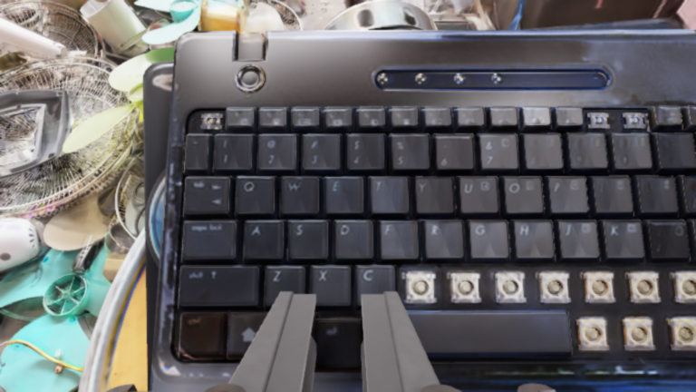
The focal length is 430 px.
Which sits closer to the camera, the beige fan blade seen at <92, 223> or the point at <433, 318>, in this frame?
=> point at <433, 318>
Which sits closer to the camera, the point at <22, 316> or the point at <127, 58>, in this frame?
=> point at <22, 316>
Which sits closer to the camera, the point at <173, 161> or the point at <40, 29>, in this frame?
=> point at <173, 161>
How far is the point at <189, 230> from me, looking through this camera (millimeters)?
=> 175
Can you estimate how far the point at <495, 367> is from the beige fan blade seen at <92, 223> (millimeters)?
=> 862
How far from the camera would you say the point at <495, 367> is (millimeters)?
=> 167
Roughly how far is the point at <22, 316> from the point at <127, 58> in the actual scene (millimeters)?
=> 716
